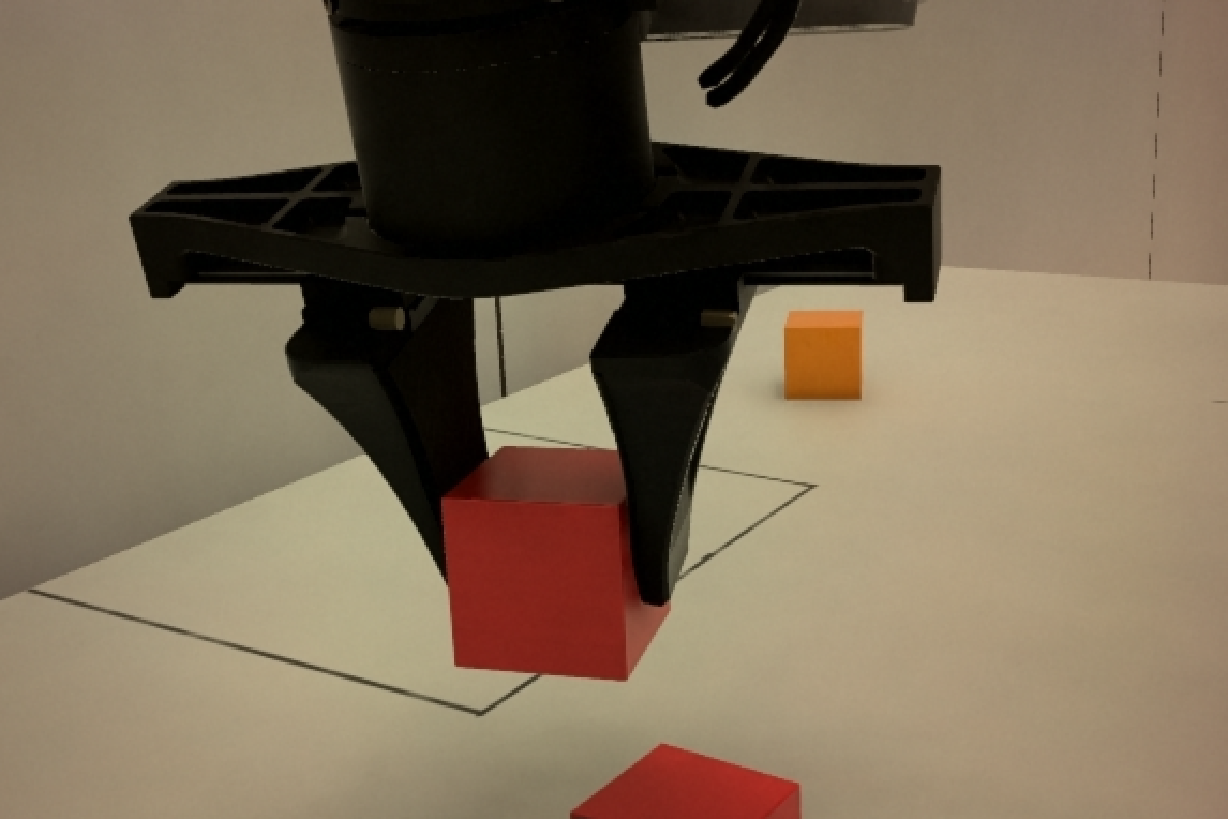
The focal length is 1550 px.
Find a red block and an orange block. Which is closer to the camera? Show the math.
Red block: pixel (511, 534), depth ≈ 32.6 cm
Orange block: pixel (826, 341), depth ≈ 80.3 cm
Compare the depths: 32.6 < 80.3
Closer: red block
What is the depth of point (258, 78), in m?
0.69
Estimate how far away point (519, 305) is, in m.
0.86
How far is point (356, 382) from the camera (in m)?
0.31
